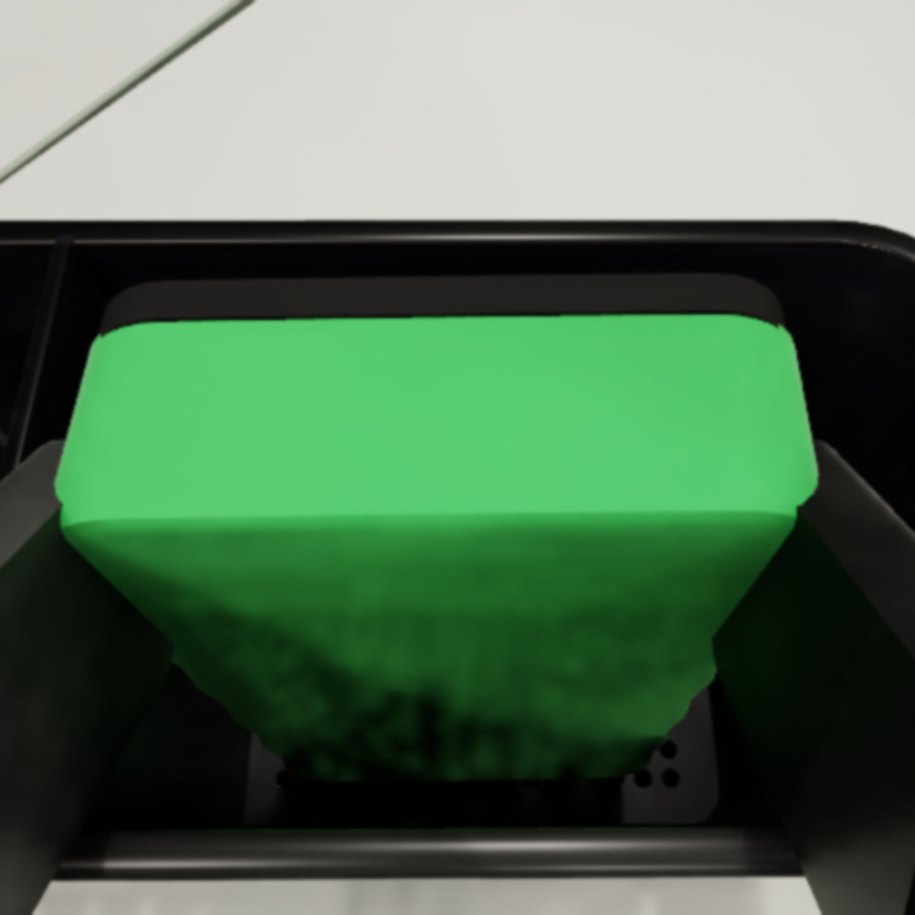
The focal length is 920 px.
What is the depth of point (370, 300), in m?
0.067
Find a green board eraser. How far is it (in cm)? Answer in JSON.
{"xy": [504, 551], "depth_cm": 6.4}
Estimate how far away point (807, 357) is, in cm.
11.2
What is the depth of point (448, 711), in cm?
10.7
